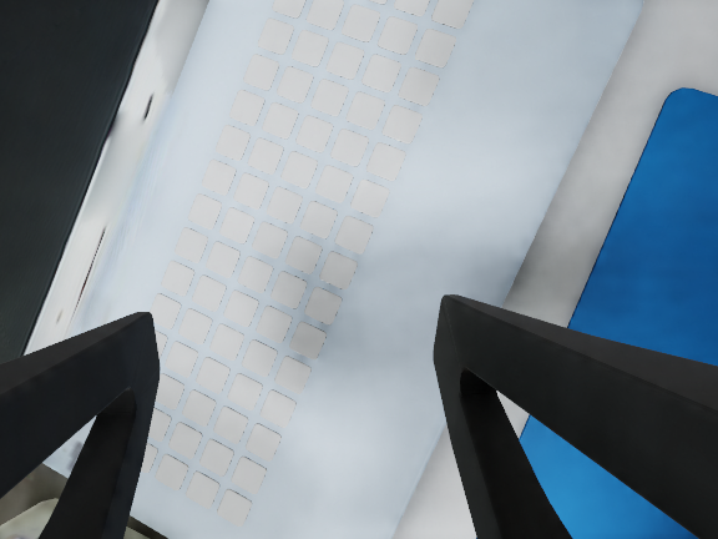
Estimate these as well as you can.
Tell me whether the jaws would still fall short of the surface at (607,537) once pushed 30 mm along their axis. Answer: Yes
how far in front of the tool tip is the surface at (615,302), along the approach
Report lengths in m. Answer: Around 0.119 m forward.
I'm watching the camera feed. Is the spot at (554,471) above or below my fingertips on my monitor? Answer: In the 2D image, the spot at (554,471) is below the fingertips.
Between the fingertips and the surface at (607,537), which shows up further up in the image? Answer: In the image, the fingertips appear further up.
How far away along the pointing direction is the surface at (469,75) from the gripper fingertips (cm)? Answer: 16.9 cm in the pointing direction.
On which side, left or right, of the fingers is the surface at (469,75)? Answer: Confirmed: right.
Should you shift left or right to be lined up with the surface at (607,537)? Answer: Right!
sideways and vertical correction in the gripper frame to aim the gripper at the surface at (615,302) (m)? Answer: Move 0.148 m right and 0.064 m down.
